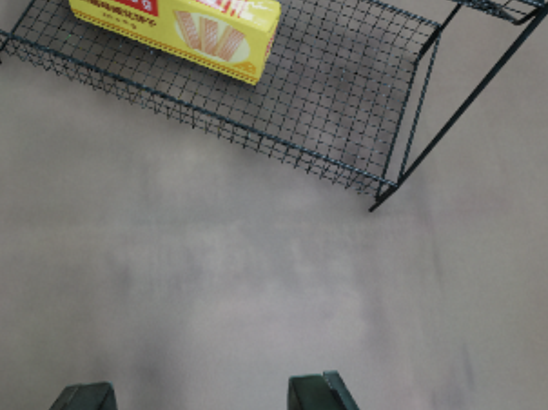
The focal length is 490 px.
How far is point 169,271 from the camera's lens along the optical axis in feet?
1.381

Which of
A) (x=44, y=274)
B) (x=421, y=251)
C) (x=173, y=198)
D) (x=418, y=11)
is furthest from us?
(x=418, y=11)

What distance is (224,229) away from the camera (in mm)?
441

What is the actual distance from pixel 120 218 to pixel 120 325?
0.302 ft

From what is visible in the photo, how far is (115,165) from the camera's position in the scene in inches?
17.29

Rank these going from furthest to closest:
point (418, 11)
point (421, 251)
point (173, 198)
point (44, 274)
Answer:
1. point (418, 11)
2. point (421, 251)
3. point (173, 198)
4. point (44, 274)

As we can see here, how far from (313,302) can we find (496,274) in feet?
0.569

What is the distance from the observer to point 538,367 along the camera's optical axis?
45.7cm

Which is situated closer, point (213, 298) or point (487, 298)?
point (213, 298)

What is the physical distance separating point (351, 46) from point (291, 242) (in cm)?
22.7

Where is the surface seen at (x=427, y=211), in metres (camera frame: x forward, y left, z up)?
(0.483, -0.142, -0.005)

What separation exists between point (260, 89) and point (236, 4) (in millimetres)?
108

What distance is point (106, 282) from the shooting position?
40.8 cm

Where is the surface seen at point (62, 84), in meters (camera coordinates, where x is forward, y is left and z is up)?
(0.453, 0.207, 0.118)

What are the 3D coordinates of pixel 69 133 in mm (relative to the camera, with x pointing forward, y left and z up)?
(440, 193, 68)

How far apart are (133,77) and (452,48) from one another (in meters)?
0.344

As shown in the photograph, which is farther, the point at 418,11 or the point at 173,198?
the point at 418,11

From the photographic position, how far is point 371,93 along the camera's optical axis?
1.679ft

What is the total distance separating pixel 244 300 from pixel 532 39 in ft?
1.426

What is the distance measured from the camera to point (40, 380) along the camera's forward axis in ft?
1.237

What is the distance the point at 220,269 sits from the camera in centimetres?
43.0

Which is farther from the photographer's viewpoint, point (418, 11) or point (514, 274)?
point (418, 11)

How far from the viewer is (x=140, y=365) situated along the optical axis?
0.395m
